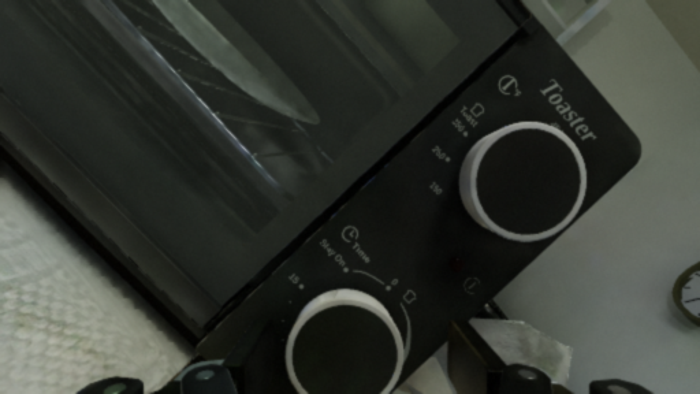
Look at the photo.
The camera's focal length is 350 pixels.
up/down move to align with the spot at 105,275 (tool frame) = 2.2 cm up
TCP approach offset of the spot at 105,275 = 1.3 cm
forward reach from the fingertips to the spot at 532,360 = 2.8 cm
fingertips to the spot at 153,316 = 9.2 cm
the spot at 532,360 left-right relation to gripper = right
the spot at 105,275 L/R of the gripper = left
